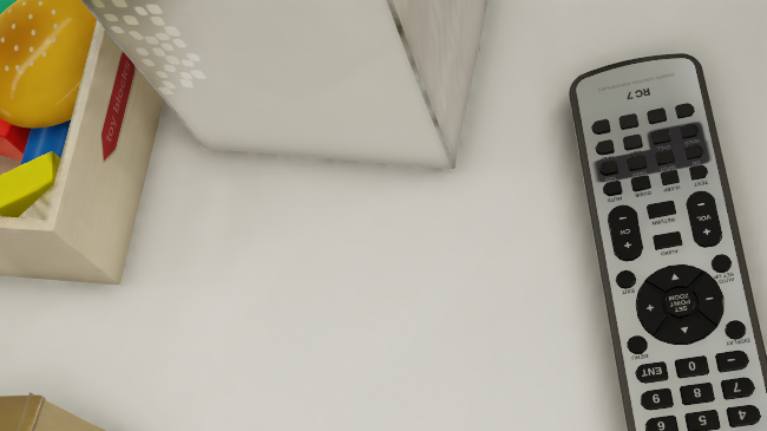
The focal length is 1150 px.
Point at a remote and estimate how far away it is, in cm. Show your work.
Pixel: (675, 222)
Opposite edges: (612, 347), (758, 322)
Apparent size = √((758 - 612)² + (347 - 322)²) = 148 px
Real size ≈ 5.0 cm
Depth = focal length · real size / apparent size = 1150 · 5.0 / 148 = 38.9 cm
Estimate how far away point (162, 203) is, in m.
0.503
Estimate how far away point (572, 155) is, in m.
0.459
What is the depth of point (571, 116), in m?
0.464
